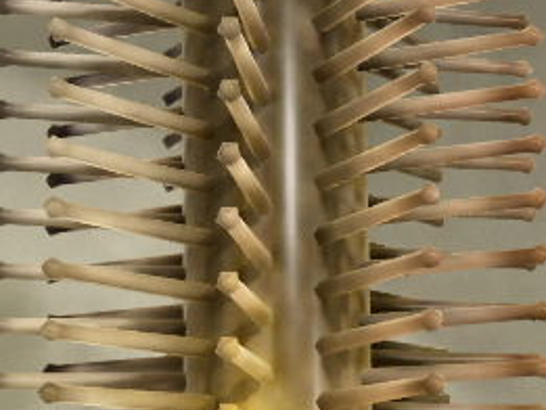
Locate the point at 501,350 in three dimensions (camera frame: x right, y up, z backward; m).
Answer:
(0.038, -0.024, -0.221)

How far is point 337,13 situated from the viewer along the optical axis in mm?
99

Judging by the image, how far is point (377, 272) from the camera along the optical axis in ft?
0.295

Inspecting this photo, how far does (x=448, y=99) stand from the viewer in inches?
3.94

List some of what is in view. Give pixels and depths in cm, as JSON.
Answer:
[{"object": "yellow round brush", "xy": [279, 11], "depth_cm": 10.1}]

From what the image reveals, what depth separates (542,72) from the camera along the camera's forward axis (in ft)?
0.621

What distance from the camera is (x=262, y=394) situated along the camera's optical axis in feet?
0.311

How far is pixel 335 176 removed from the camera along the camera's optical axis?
0.316 ft

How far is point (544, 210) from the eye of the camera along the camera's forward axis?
203mm

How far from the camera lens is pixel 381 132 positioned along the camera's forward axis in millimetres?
218
